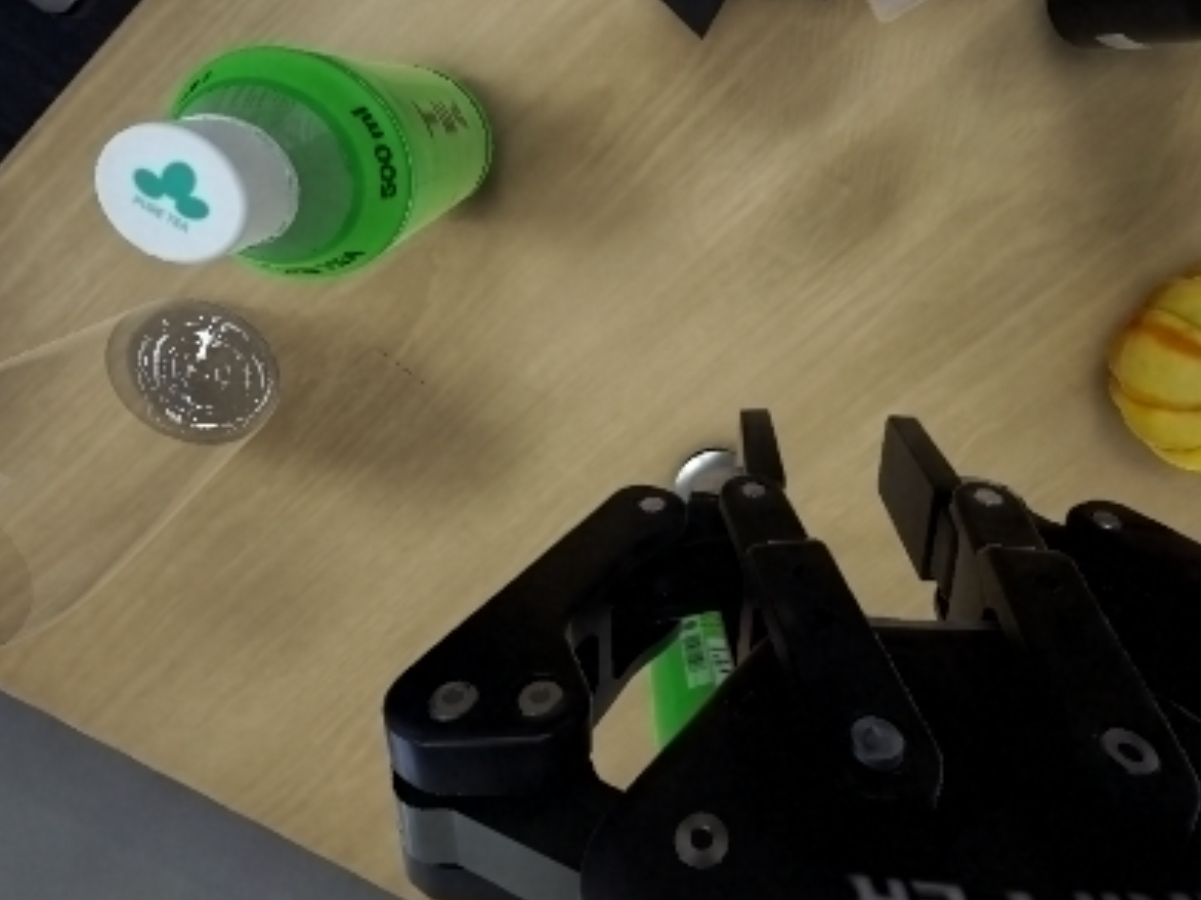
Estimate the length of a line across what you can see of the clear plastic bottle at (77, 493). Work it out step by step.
Real span: about 9.1 cm
Endpoints: (18, 356), (113, 576)
Apparent span = sqrt((113 - 18)^2 + (576 - 356)^2) = 240 px
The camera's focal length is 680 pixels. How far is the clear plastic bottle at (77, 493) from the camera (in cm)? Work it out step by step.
Distance from the camera = focal length * real span / apparent span = 680 * 9.1 / 240 = 25.8 cm
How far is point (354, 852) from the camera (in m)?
0.510
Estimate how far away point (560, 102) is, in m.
0.340
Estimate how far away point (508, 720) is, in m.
0.074
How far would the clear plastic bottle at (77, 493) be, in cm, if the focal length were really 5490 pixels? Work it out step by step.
Distance from the camera = focal length * real span / apparent span = 5490 * 9.1 / 240 = 208.2 cm
